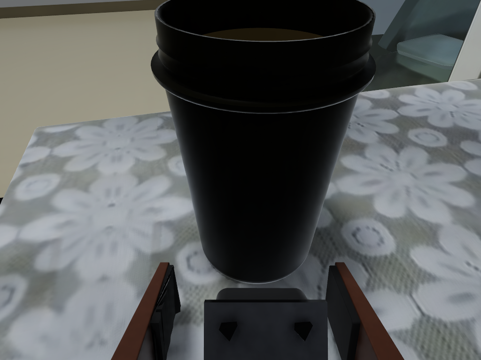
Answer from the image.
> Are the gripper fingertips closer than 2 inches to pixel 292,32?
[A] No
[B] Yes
A
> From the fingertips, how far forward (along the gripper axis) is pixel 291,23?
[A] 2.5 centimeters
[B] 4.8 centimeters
B
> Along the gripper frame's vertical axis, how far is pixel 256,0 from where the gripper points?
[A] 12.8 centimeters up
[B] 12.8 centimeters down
A
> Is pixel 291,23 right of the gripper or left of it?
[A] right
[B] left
A
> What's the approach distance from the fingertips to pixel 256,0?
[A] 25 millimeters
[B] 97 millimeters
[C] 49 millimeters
C
